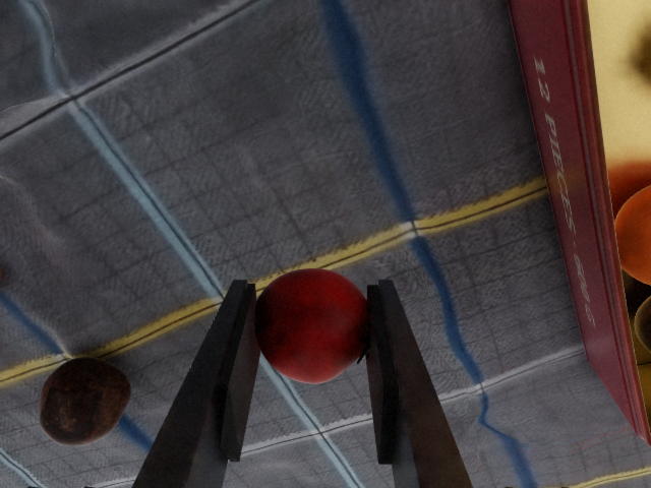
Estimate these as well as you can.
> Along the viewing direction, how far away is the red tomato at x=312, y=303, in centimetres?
The camera is 11.4cm from the red tomato at x=312, y=303.
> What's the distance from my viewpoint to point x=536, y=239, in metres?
About 0.203m from the camera.
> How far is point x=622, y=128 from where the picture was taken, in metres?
Somewhere near 0.173m.
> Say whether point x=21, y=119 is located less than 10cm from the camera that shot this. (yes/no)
no
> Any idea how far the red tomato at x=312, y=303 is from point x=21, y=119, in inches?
Estimated: 5.8in.
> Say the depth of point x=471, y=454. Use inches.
11.2in or so.
